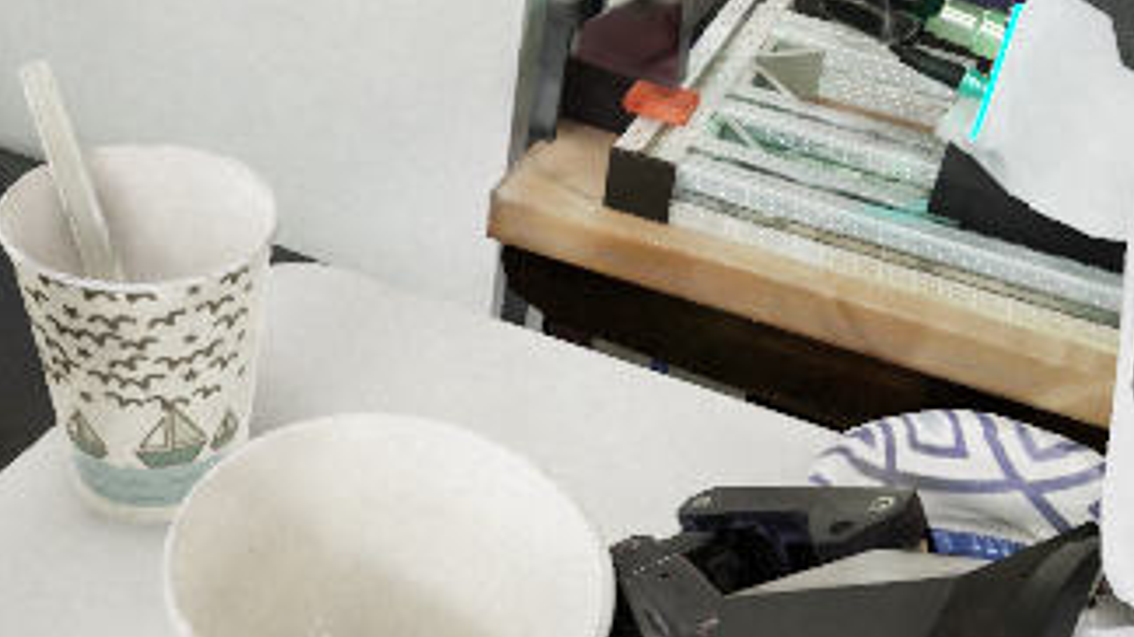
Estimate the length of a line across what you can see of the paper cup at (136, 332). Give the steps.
Real span ≈ 7.7 cm
Edge pixels: (42, 363), (265, 292)
Span in the image = √((265 − 42)² + (363 − 292)²) = 234 px
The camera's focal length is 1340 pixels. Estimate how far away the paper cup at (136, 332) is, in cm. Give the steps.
Distance = focal length × real span ÷ span in the image = 1340 × 7.7 ÷ 234 = 44.1 cm
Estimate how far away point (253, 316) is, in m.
0.452
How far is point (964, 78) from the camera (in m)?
0.747
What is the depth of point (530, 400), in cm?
56.6
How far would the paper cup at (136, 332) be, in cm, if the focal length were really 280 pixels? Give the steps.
Distance = focal length × real span ÷ span in the image = 280 × 7.7 ÷ 234 = 9.2 cm
